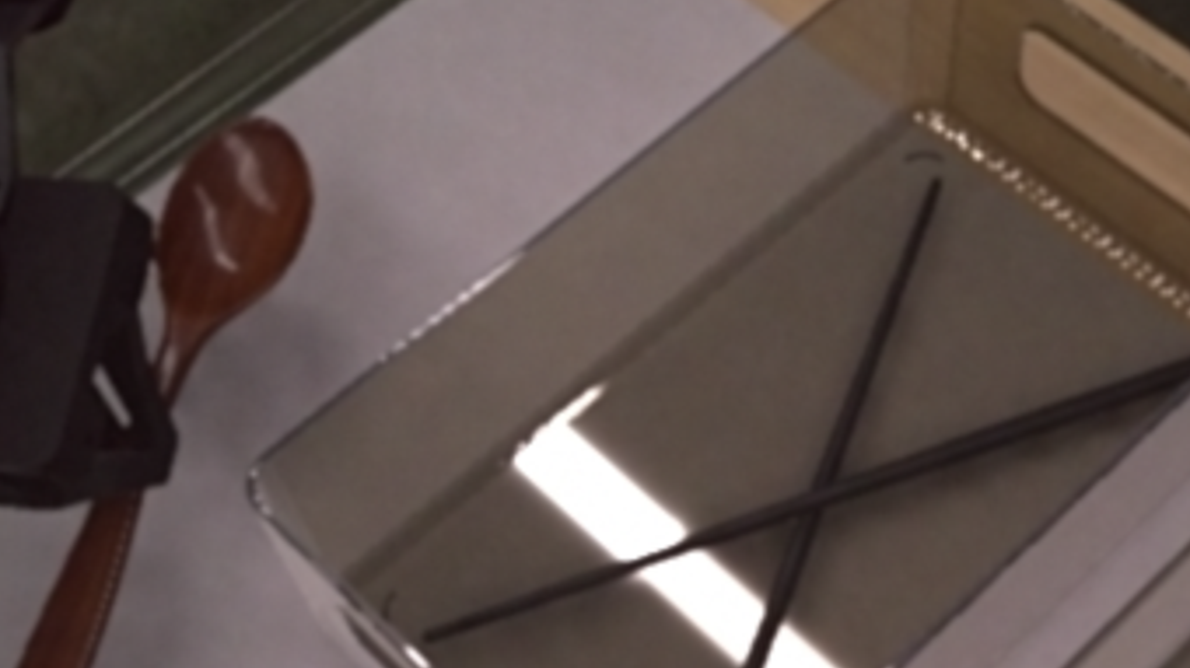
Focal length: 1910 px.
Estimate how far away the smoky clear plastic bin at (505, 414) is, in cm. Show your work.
Actual size ~ 16.4 cm
Opposite edges: (609, 176), (1042, 622)
Apparent size = sqrt((1042 - 609)**2 + (622 - 176)**2) = 622 px
Depth = focal length * actual size / apparent size = 1910 * 16.4 / 622 = 50.4 cm
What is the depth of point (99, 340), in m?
0.40
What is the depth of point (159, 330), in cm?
58.5
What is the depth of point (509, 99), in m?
0.62
